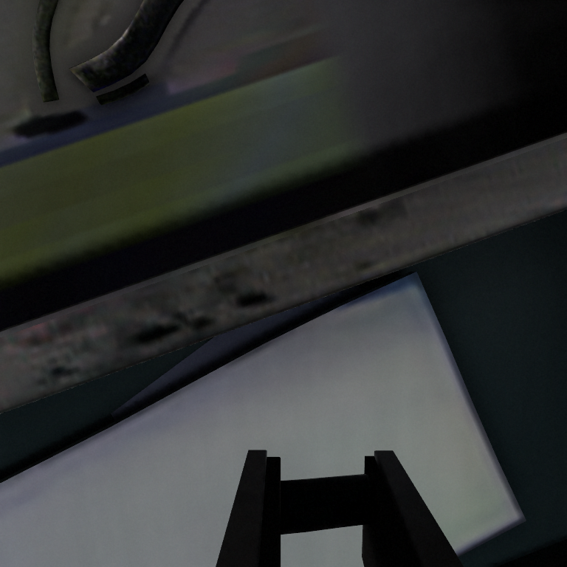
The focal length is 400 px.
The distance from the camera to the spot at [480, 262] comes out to 193 millimetres.
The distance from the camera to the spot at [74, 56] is 237 millimetres.
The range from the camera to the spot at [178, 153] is 246 millimetres.
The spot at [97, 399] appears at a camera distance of 185 millimetres.
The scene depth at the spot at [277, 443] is 176 millimetres.
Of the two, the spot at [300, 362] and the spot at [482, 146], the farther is the spot at [482, 146].
